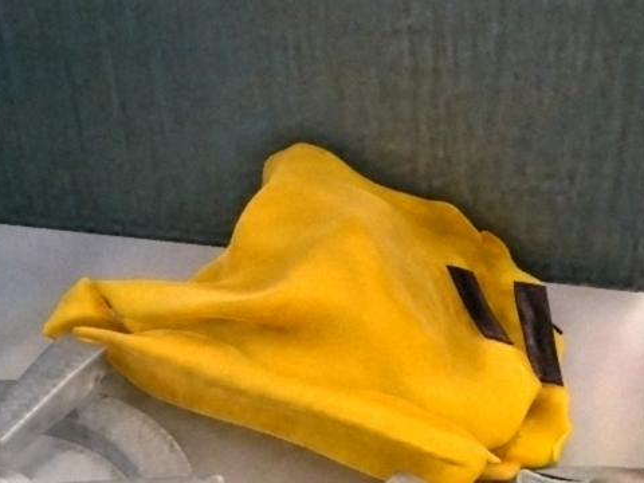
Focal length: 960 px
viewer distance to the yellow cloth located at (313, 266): 264 millimetres
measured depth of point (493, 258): 350 millimetres
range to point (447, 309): 303 millimetres
